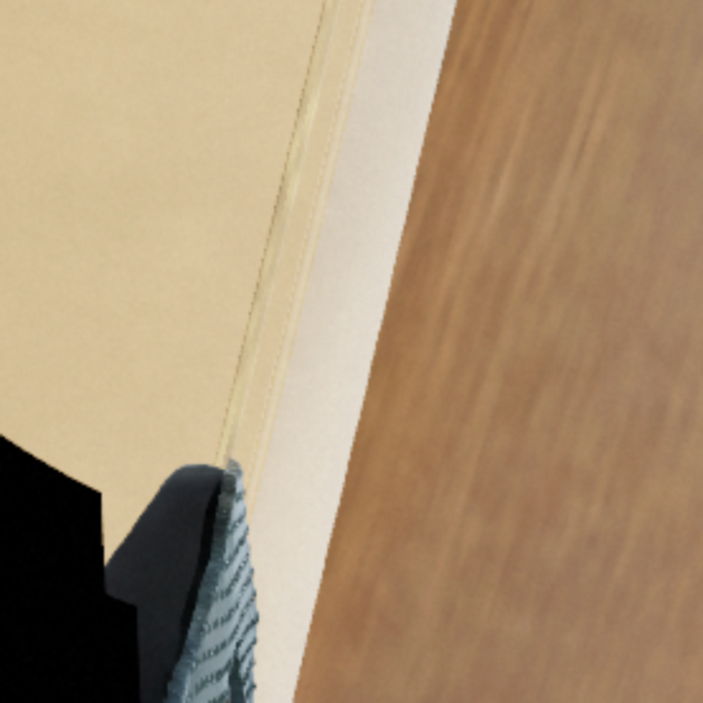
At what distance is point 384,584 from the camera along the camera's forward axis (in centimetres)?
25.4

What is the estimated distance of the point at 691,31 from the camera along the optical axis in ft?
0.809

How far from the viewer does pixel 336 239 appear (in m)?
0.160

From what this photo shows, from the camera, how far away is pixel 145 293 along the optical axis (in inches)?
6.06

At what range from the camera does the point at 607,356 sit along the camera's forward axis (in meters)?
0.249

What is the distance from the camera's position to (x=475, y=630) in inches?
9.94

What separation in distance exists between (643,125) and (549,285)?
0.027 meters

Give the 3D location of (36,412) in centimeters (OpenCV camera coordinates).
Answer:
(-2.7, 0.5, 15.5)

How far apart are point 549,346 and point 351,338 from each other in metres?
0.078

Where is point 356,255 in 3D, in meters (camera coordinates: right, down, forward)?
(0.001, -0.009, 0.170)

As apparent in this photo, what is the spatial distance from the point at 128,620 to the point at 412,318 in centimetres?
23.5

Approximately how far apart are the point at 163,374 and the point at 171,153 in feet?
0.063

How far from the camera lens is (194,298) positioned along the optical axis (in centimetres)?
15.3

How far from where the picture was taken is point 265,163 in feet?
0.500

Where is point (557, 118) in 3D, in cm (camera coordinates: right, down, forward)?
(3.0, -3.4, 24.9)

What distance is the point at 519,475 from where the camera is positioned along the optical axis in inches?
9.89
